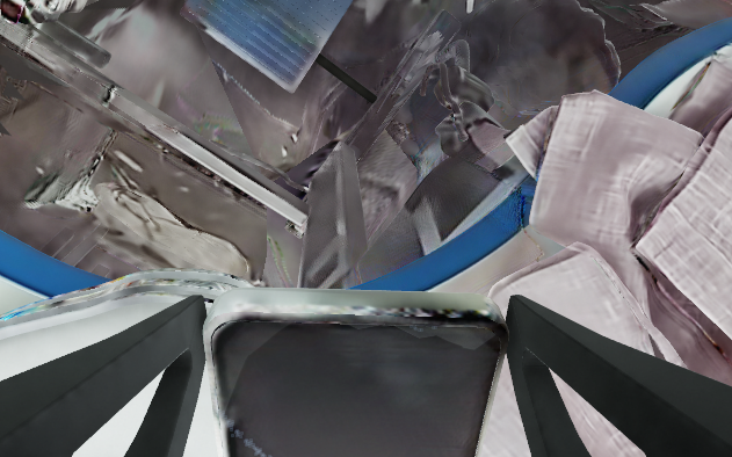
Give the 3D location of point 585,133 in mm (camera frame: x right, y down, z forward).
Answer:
(114, -49, 260)

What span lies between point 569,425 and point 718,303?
0.164 metres

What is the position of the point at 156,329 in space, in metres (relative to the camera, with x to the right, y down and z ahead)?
(-0.042, 0.020, 0.096)

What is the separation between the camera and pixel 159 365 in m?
0.097

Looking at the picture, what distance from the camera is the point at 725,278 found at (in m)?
0.225

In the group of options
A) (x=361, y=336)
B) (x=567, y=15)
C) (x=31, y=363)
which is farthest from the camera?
(x=567, y=15)

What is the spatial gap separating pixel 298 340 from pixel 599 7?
3.322ft

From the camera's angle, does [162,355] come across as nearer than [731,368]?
Yes

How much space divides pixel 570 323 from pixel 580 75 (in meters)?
0.722

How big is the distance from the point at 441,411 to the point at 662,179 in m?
0.177

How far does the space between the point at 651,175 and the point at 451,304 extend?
6.70 inches

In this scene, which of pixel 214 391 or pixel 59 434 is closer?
pixel 59 434

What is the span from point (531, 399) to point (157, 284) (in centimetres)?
18.7

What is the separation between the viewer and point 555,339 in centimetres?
9.9

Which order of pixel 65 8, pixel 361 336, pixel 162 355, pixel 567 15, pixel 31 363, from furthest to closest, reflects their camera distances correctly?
pixel 567 15, pixel 31 363, pixel 65 8, pixel 361 336, pixel 162 355

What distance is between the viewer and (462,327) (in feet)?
0.398

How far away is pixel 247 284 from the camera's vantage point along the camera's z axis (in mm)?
262

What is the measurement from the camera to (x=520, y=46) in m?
0.761

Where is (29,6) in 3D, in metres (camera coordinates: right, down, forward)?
(-0.130, -0.086, 0.189)

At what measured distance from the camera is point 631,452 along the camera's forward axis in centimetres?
26.6

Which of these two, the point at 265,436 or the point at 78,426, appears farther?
the point at 265,436

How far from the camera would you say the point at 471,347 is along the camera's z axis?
0.124 m

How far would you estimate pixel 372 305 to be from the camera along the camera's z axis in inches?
4.81
